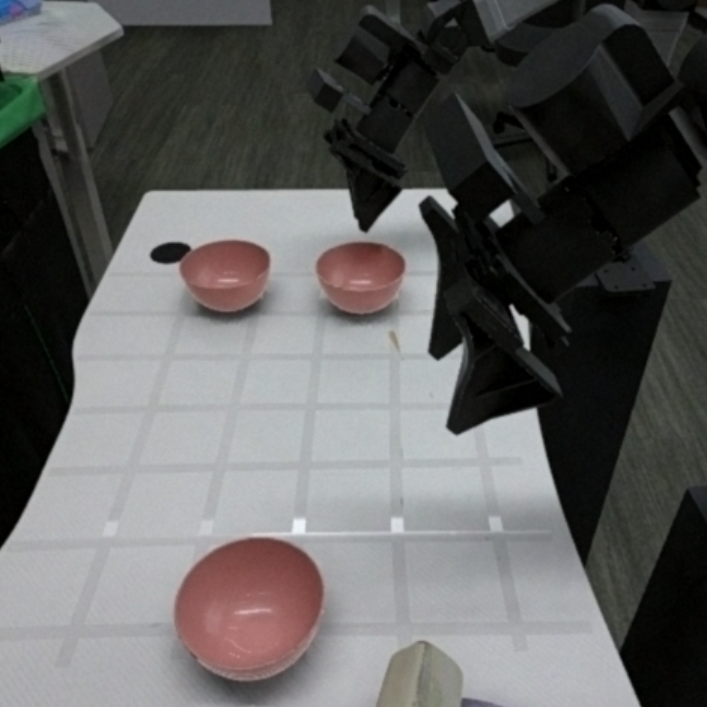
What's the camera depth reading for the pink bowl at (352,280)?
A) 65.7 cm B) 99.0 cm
B)
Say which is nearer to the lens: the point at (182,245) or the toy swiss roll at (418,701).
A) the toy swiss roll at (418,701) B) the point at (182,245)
A)
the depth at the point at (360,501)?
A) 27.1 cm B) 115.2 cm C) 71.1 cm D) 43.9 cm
C)
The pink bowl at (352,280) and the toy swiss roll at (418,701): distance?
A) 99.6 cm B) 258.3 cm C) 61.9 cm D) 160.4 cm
C)
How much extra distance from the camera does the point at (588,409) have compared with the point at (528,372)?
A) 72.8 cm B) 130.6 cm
A)
